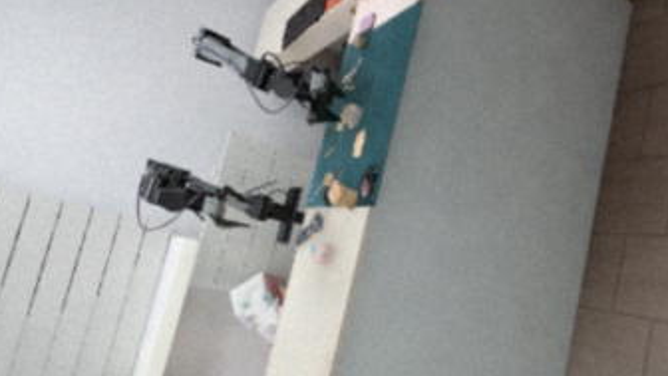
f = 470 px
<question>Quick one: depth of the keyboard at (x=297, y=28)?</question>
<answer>roughly 2.24 m</answer>
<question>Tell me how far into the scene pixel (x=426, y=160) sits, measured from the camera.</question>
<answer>roughly 1.37 m</answer>
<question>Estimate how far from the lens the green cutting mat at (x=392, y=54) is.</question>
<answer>roughly 1.40 m</answer>
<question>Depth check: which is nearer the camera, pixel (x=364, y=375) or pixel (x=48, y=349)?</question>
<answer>pixel (x=364, y=375)</answer>
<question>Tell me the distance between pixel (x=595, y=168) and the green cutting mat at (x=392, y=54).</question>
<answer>roughly 0.99 m</answer>
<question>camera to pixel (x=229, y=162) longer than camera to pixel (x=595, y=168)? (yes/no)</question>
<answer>yes</answer>
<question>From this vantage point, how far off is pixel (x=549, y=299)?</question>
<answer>roughly 1.60 m</answer>
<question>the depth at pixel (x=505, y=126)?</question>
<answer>roughly 1.53 m</answer>
